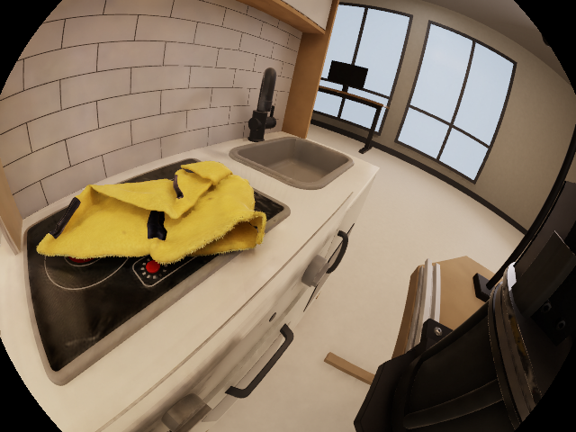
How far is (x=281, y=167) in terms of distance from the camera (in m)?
0.495

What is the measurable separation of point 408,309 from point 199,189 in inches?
9.60

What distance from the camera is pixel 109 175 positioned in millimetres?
229

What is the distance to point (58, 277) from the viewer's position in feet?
0.319

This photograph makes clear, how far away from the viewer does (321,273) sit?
0.228 m

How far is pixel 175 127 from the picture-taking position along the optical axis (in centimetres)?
29.3

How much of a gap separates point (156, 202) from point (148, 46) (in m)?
0.226

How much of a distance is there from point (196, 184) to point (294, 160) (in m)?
0.364

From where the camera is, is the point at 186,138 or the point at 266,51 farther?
the point at 266,51

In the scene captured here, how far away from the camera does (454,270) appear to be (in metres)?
0.235

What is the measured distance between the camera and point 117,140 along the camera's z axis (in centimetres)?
21.8

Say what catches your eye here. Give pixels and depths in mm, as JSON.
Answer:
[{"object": "yellow cloth", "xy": [199, 207], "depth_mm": 179}, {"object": "oven knob", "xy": [307, 279], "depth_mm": 220}]

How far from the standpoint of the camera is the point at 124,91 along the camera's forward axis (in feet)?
0.625

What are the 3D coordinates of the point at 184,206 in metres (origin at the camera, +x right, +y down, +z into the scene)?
(-0.086, -0.008, 0.166)

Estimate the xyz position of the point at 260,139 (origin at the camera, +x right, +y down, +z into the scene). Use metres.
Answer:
(-0.059, -0.162, 0.438)

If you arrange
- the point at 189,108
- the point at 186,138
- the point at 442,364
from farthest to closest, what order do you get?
the point at 186,138 > the point at 189,108 > the point at 442,364

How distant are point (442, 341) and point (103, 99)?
390mm

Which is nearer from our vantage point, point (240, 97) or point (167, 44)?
point (167, 44)
